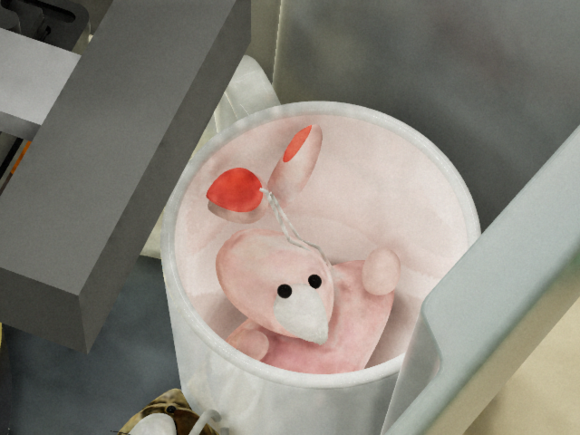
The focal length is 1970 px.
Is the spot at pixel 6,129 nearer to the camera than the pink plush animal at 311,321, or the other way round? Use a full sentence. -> Of the spot at pixel 6,129 and the pink plush animal at 311,321, the one nearer the lens is the spot at pixel 6,129.
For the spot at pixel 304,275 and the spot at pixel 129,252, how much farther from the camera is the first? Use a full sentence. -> The front-to-back separation from the spot at pixel 129,252 back to the spot at pixel 304,275 is 9.4 centimeters.
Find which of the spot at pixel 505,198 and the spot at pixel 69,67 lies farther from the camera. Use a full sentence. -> Of the spot at pixel 505,198 and the spot at pixel 69,67, the one with the larger depth is the spot at pixel 505,198.
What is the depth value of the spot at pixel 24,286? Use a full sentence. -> The estimated depth of the spot at pixel 24,286 from the camera is 40.2 centimeters.
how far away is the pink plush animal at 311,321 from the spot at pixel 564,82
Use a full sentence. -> The distance separating the spot at pixel 564,82 and the pink plush animal at 311,321 is roughly 9.9 centimeters.
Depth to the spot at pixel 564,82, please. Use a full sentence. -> Seen from the camera, the spot at pixel 564,82 lies at a depth of 45.8 centimeters.
